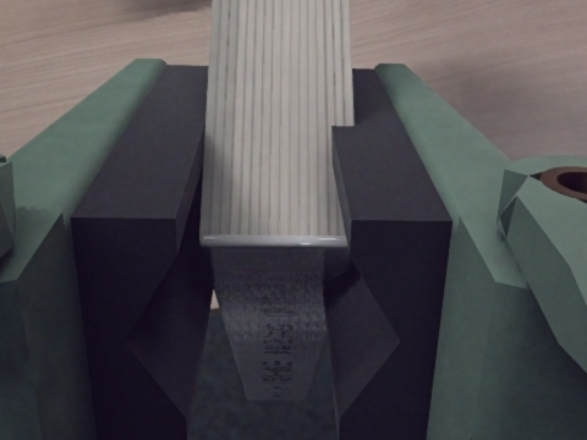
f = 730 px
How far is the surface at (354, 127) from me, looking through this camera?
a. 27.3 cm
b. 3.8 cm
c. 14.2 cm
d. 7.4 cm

d.

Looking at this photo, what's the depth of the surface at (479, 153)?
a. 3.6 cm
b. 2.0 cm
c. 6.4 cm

c.

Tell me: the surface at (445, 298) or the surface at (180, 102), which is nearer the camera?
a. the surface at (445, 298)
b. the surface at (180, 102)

a.

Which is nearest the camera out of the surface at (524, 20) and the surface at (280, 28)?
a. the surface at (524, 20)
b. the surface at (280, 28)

b.

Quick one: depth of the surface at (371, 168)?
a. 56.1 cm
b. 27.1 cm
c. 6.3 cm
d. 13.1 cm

c.

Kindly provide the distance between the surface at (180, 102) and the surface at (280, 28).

1.4 cm

